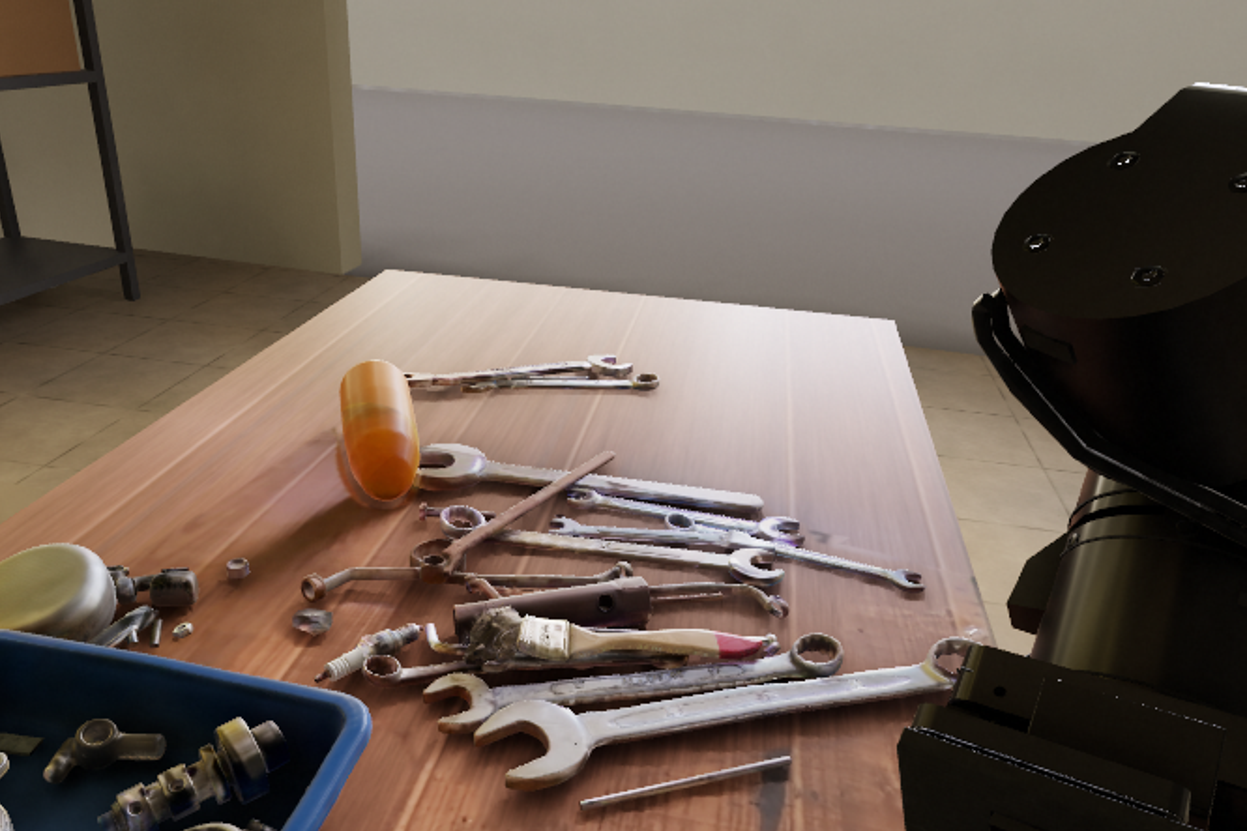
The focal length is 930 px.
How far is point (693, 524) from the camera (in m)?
0.550
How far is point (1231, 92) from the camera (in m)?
0.196
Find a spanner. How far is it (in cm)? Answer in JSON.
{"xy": [897, 581], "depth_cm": 51.2}
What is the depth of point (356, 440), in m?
0.560
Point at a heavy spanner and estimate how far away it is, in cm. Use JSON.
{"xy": [474, 465], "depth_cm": 60.0}
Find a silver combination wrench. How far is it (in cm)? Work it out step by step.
Pixel: (639, 684)
Edge pixels: (468, 702), (842, 660)
Size in the image = √((842 − 468)² + (702 − 660)²) = 376 px
Physical size ≈ 17.3 cm
Distance from the camera = focal length × physical size / size in the image = 930 × 17.3 / 376 = 42.8 cm
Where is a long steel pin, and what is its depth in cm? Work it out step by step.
Pixel: (725, 772)
Edge pixels: (579, 806), (791, 759)
Size in the image = √((791 − 579)² + (806 − 759)²) = 217 px
Physical size ≈ 9.2 cm
Distance from the camera = focal length × physical size / size in the image = 930 × 9.2 / 217 = 39.4 cm
